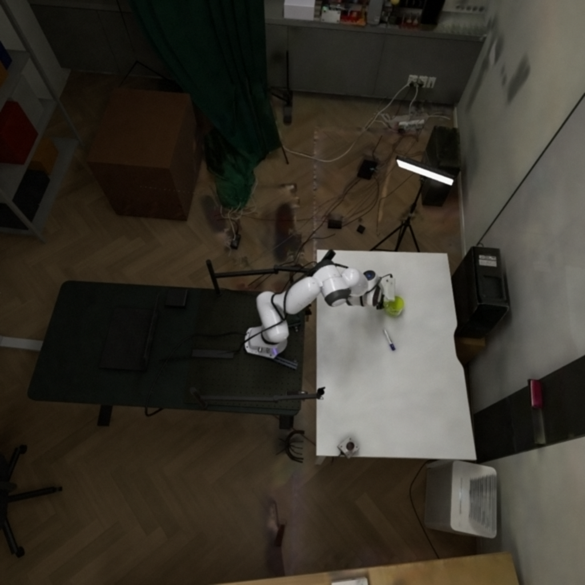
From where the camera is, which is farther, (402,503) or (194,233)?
(194,233)

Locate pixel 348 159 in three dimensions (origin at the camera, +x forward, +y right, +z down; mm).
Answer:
(4049, 501, -1183)

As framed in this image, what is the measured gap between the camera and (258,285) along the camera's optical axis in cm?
348.7

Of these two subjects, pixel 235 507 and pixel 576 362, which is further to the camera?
pixel 235 507

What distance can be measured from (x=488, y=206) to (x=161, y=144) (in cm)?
236.6

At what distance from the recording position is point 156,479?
2878mm

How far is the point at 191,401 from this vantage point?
7.580 feet

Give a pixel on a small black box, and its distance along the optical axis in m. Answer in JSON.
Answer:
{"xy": [177, 296], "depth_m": 2.537}

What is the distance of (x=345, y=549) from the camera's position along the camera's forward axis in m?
2.723

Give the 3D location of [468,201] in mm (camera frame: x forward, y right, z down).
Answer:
(3639, 1411, -725)

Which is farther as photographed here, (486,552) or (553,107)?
(486,552)

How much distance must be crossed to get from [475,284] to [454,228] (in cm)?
127.3

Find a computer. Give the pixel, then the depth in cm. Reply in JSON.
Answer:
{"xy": [474, 291], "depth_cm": 259.5}

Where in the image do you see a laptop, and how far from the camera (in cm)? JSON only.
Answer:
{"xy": [118, 354], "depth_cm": 240.7}

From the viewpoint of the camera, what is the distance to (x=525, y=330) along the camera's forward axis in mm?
2450

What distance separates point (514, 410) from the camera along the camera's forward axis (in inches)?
97.74

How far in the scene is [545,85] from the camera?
8.331 ft

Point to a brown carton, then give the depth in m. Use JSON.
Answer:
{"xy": [173, 157], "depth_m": 3.251}

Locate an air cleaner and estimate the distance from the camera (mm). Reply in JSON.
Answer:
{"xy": [460, 487], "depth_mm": 2409}

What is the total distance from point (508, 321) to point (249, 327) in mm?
1516

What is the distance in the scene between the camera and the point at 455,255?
11.910ft

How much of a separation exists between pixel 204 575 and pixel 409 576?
1246 mm
